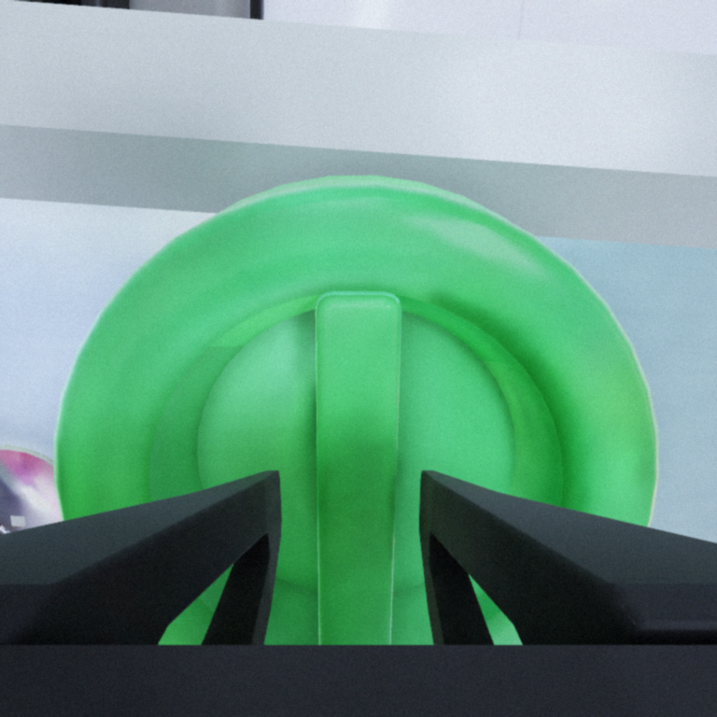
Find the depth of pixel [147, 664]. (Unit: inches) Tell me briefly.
From where the picture was taken, pixel [147, 664] is about 1.1 in away.
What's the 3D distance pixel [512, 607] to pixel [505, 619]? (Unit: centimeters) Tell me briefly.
The straight-line distance between pixel [512, 607] and pixel [505, 619] is 7.3 cm.
